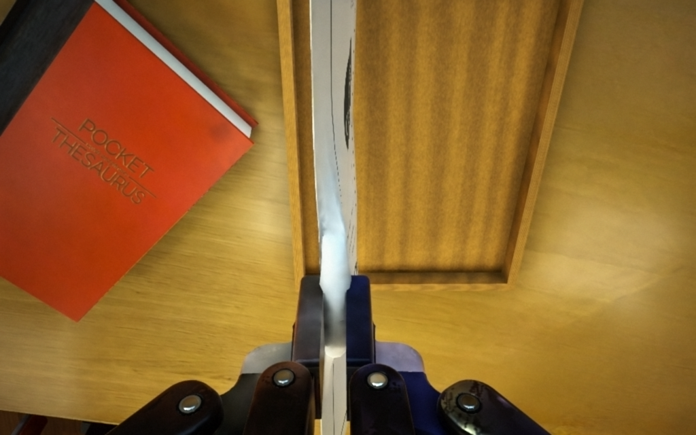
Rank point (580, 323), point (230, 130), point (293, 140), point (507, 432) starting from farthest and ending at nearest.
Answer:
point (580, 323)
point (293, 140)
point (230, 130)
point (507, 432)

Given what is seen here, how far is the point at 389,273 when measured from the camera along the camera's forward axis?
0.413 m

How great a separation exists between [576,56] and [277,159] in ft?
0.796

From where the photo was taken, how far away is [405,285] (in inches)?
15.75

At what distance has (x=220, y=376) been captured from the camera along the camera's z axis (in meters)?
0.489

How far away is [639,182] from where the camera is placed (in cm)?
38.1

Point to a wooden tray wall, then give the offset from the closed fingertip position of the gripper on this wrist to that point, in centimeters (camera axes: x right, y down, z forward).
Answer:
(558,47), offset (14.9, -14.4, 16.5)

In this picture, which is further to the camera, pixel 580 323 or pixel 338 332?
pixel 580 323

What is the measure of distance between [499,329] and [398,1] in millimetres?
333

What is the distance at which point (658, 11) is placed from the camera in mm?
315

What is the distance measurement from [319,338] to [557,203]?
1.122ft

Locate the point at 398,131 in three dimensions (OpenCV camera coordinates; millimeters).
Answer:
(40, -68, 347)

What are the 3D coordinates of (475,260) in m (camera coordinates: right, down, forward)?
(0.118, 0.040, 0.409)

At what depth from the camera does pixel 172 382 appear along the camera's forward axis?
493 millimetres

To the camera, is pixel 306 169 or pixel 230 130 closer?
pixel 230 130

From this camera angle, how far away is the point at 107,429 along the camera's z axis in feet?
2.206

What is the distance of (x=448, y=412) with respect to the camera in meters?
0.088

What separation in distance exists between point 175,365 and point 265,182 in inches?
9.70
